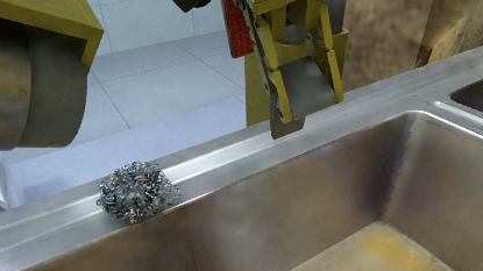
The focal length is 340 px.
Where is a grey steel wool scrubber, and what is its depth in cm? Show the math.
Position in the image: (134, 194)
Endpoints: (122, 167), (148, 214)
Size in pixels = √((148 − 122)² + (214 − 167)²) = 54 px
True size ≈ 4.3 cm
Depth = focal length × true size ÷ size in pixels = 340 × 4.3 ÷ 54 = 27.1 cm
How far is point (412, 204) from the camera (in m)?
0.456
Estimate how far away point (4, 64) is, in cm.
15.9
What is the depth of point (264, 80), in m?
0.183
